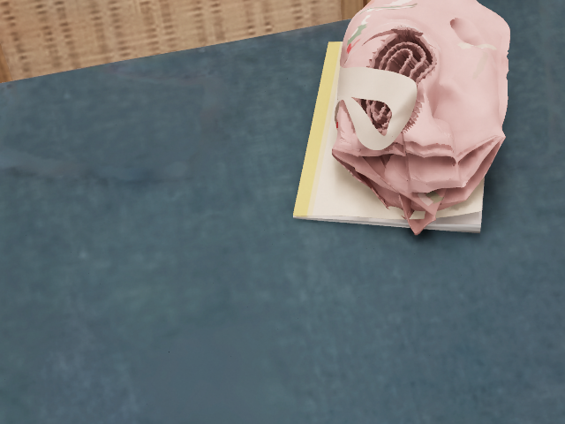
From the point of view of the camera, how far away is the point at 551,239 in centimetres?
85.1

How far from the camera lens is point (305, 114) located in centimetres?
95.5

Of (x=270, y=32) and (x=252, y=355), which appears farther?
(x=270, y=32)

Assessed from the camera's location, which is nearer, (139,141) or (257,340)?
(257,340)

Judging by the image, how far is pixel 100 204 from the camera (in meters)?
0.90

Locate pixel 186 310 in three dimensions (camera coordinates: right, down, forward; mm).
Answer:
(-71, 73, 829)

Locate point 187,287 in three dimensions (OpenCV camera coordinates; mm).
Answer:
(-72, 57, 843)

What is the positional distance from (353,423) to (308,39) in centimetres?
39.7

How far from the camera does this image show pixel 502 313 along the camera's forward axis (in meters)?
0.81

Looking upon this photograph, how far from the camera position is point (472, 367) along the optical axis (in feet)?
2.56

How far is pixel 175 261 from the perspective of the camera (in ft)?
2.82

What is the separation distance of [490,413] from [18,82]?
51.6 cm

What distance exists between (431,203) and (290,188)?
121 mm

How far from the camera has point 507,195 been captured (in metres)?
0.88

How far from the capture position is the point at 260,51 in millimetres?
1010

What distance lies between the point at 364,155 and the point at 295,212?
2.91 inches

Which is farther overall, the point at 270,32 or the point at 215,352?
the point at 270,32
